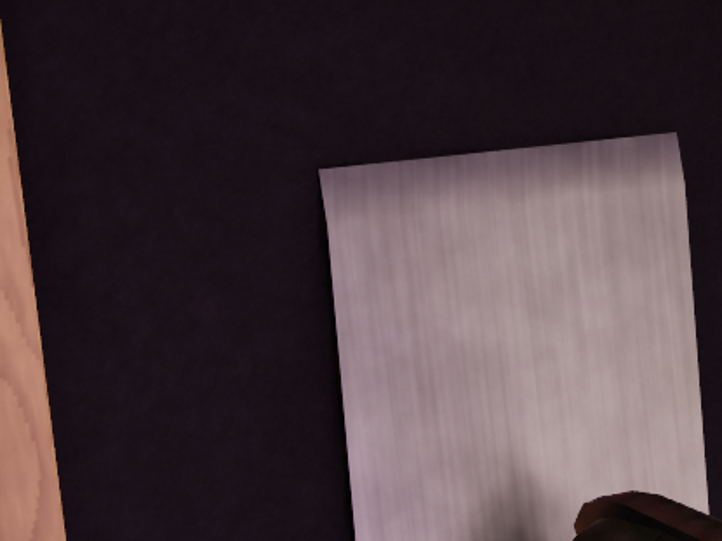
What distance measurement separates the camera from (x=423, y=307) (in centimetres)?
27.8

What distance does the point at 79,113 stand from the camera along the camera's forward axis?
0.255 m

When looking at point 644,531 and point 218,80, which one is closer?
point 644,531

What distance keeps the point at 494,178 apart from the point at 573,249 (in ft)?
0.056

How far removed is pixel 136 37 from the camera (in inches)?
10.19

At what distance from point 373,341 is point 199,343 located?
2.6 centimetres

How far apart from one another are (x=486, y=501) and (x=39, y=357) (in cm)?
8.9

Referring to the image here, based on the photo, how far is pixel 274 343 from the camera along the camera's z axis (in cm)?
27.0

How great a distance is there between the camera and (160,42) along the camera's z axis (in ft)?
0.854

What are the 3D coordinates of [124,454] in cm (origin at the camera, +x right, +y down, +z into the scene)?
(-3.2, 2.5, 25.9)

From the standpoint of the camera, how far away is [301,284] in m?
0.271

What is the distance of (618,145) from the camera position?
29.5cm

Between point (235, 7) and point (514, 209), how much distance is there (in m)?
0.052

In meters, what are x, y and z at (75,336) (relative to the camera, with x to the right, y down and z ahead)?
(-0.038, 0.009, 0.256)

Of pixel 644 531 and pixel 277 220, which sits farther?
pixel 277 220

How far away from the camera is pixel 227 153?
0.265 meters

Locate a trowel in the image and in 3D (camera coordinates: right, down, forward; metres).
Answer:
(564, 273), at (0.030, 0.001, 0.290)
